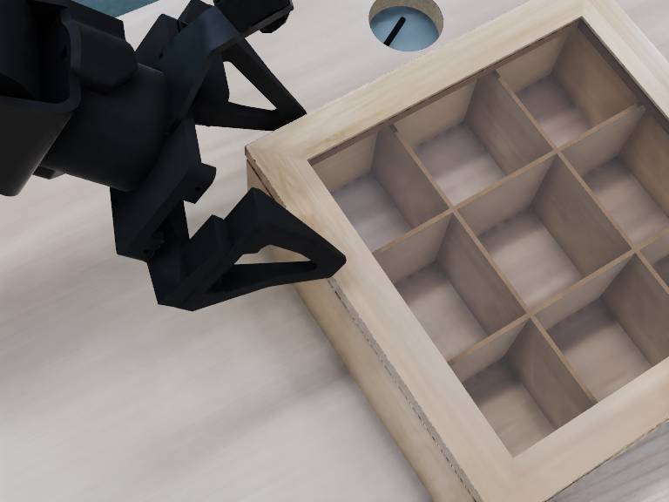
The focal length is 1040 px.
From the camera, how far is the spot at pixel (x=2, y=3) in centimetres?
42.0

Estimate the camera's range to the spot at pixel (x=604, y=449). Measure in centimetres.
48.9

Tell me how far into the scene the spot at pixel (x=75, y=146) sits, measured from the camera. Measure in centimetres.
43.2

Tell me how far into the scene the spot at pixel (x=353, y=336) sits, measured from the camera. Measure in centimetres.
54.0

